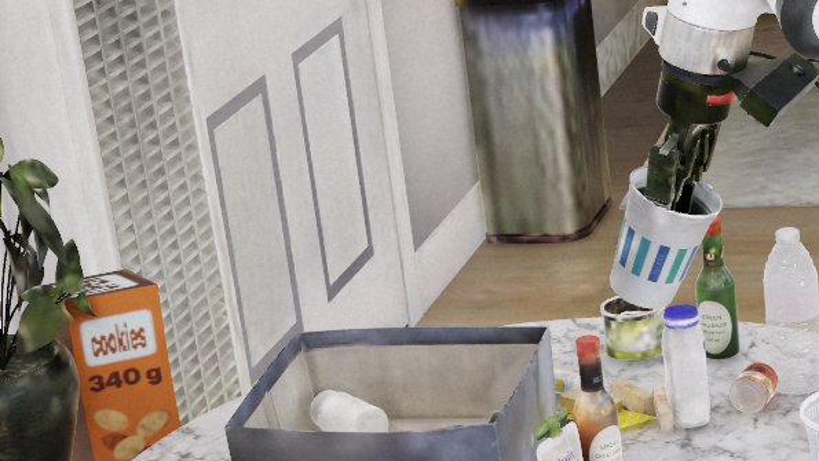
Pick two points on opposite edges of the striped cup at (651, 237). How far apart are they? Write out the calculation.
Real size ≈ 8.0 cm
Edge pixels: (620, 229), (696, 250)
Apparent size = √((696 − 620)² + (250 − 229)²) = 79 px
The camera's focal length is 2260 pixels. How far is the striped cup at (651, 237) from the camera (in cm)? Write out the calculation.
Distance = focal length × real size ÷ apparent size = 2260 × 8.0 ÷ 79 = 228.9 cm
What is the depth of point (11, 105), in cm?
329.1
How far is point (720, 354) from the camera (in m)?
2.780
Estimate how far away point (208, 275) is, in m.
3.661
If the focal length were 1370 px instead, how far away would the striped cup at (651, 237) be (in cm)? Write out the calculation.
Distance = focal length × real size ÷ apparent size = 1370 × 8.0 ÷ 79 = 138.7 cm
